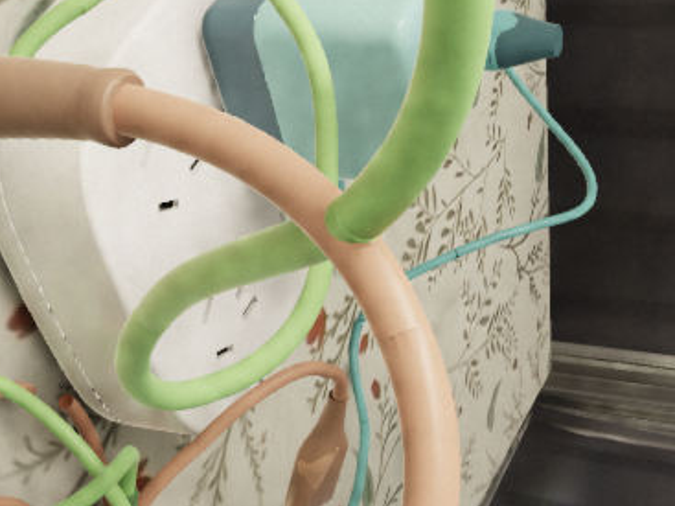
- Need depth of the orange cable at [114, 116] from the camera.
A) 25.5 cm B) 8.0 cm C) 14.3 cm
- B) 8.0 cm
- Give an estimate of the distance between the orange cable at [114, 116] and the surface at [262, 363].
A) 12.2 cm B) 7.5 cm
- B) 7.5 cm
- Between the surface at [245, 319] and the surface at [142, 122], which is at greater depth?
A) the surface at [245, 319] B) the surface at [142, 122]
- A) the surface at [245, 319]
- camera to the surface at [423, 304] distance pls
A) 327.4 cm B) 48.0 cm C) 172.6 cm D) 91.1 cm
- B) 48.0 cm
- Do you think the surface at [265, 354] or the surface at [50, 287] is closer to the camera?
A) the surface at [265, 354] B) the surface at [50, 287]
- A) the surface at [265, 354]
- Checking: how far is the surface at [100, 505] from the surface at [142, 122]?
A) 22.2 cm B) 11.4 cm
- A) 22.2 cm
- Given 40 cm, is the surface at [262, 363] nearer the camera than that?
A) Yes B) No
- A) Yes
